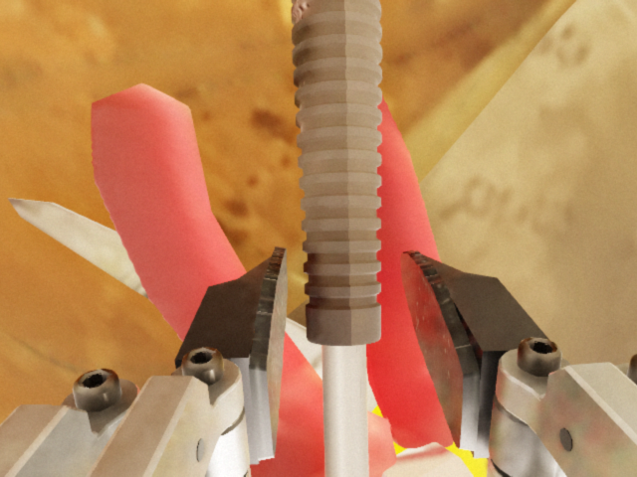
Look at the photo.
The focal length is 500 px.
Can you see if the yellow handled scissors at pixel x=79, y=231 is left of the fingertips?
=> yes
The point at x=394, y=169 or the point at x=606, y=332 — which is the hand nearer to?
=> The point at x=394, y=169, it's closer.
In the end effector's frame, what is the left/right and up/down move toward the point at x=589, y=55, in metres?
=> 0.079 m right and 0.053 m up, then it's aligned.
Is the yellow handled scissors at pixel x=79, y=231 still farther away than 0.04 m along the line the tool tip is pointing?
=> no
Still short of the point at x=589, y=55 after the jaws advance 0.07 m straight ahead?
=> no
